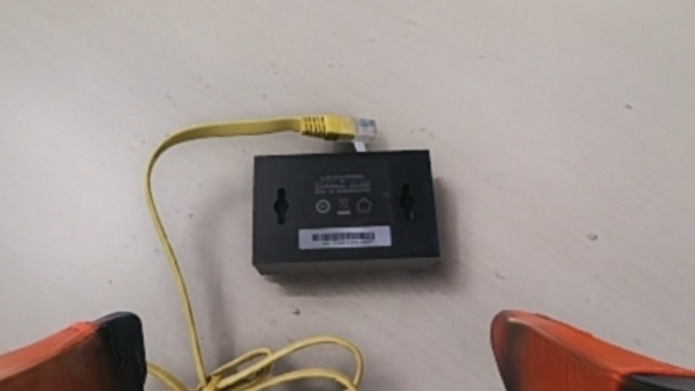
For a two-finger grasp, how wide is the black network box at column 380, row 195? 5.6 centimeters or so.
From end to end, how long is the black network box at column 380, row 195? Roughly 8.2 centimeters.
What depth does the camera see the black network box at column 380, row 195 at? 20.0 centimeters or so.
